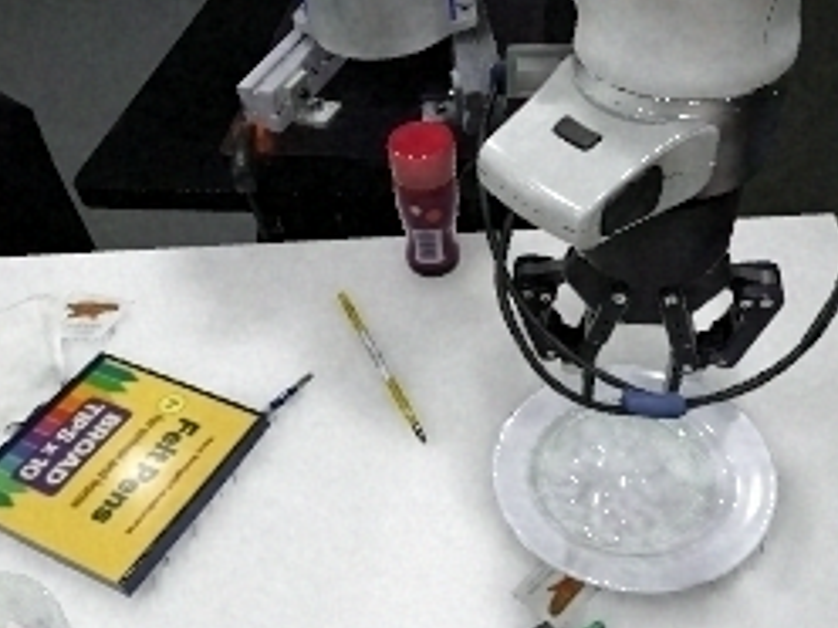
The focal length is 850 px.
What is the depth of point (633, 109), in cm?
32.7
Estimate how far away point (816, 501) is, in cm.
55.8
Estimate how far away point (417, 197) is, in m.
0.656
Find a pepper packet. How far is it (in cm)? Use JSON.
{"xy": [545, 585], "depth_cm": 53.2}
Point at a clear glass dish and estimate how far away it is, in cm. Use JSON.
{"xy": [576, 481], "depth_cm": 54.9}
